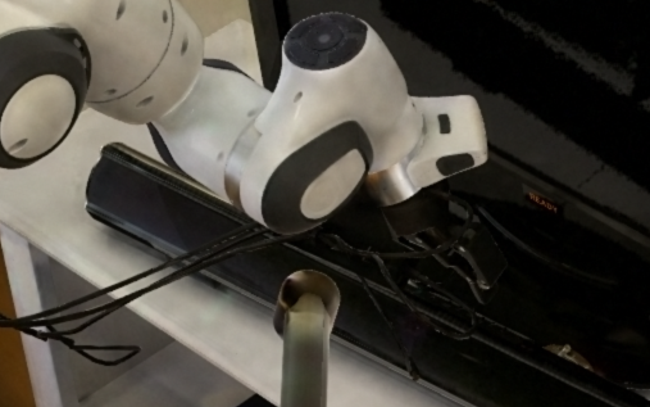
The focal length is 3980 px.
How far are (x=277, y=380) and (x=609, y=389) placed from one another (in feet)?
1.127

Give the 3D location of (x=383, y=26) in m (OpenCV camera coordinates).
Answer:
(0.054, -0.162, 3.651)

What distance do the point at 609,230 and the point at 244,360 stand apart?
0.361 m

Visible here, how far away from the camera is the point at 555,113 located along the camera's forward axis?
350.5 centimetres

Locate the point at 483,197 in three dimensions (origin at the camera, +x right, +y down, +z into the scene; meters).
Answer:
(0.146, -0.006, 3.656)

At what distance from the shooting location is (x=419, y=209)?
132.69 inches

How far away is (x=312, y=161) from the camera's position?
3229mm

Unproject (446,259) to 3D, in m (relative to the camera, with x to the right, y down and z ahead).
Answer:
(0.105, 0.049, 3.425)

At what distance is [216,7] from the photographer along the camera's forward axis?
4.186m

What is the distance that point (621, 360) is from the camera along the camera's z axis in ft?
11.626

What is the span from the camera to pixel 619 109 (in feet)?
11.232

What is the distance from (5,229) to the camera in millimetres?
3912

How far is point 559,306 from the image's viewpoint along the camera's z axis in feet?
11.847

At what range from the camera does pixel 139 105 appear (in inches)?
120.71
